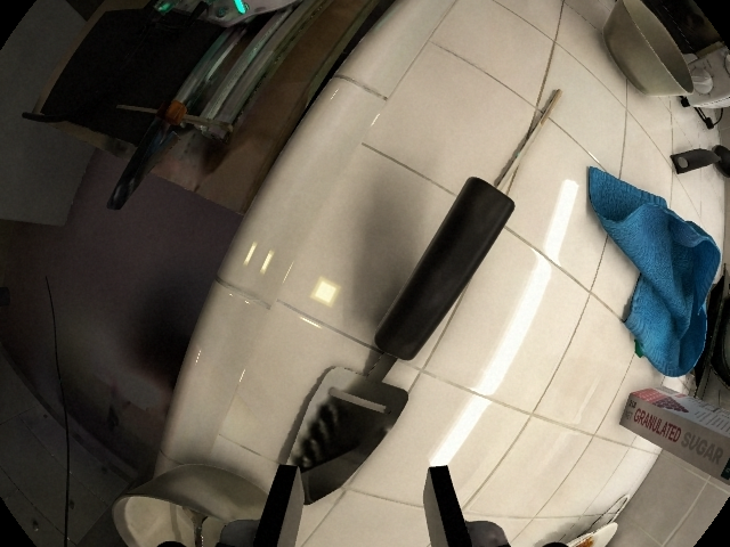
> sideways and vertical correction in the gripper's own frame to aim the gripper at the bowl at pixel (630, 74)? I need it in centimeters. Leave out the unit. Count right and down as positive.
[30.7, -28.7]
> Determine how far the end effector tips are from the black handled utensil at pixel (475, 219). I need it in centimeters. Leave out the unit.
12.0
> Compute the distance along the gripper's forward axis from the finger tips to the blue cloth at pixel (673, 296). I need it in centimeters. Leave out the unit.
9.5
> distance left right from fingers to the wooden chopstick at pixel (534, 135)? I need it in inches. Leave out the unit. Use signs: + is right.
5.1
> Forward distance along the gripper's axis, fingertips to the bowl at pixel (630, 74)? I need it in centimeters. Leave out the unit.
14.3
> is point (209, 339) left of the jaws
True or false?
True
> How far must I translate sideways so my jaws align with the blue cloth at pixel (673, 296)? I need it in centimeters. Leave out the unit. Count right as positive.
31.2
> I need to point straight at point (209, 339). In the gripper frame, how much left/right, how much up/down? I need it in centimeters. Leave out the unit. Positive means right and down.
[-9.8, -2.3]
